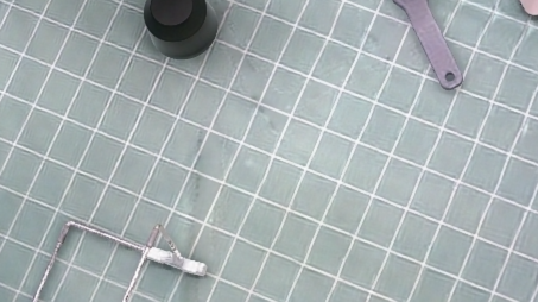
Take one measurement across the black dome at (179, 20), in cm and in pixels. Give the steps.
Actual size ≈ 7.2 cm
Opposite edges: (149, 35), (210, 5)
Apparent size = √((210 − 149)² + (35 − 5)²) = 68 px
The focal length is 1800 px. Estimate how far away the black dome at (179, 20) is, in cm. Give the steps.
Distance = focal length × actual size ÷ apparent size = 1800 × 7.2 ÷ 68 = 190.6 cm
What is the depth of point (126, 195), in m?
1.928
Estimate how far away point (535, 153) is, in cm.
188.2
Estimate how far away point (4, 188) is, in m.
1.949
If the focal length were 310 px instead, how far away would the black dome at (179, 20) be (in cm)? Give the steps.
Distance = focal length × actual size ÷ apparent size = 310 × 7.2 ÷ 68 = 32.8 cm
